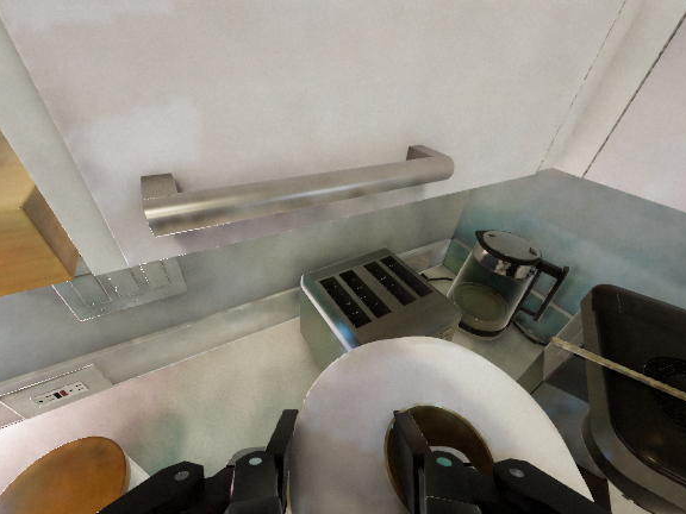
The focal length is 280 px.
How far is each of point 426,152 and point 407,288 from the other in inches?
16.64

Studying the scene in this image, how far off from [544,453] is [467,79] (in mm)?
211

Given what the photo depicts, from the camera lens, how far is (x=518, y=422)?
0.399 feet

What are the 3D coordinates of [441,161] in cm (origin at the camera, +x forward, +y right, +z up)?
(17.3, 6.2, 6.0)

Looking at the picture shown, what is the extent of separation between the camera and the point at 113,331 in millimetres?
507

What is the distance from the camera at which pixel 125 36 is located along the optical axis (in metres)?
0.10

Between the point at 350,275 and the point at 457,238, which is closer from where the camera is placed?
the point at 350,275

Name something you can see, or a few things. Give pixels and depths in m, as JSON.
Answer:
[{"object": "electric kettle", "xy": [492, 268], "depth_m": 0.626}, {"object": "wooden stick", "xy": [655, 384], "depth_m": 0.273}]

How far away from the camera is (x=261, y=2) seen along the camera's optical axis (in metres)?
0.11

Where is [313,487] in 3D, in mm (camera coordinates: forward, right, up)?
(98, -10, -82)

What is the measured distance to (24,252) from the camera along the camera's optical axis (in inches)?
4.46

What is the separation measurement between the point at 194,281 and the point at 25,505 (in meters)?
0.33

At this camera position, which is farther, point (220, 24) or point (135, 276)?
point (135, 276)

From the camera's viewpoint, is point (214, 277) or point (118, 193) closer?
point (118, 193)

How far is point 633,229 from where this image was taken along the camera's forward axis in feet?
1.81

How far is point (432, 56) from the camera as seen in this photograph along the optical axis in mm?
162

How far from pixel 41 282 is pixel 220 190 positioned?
9.3cm

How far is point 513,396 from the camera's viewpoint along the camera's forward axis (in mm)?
132
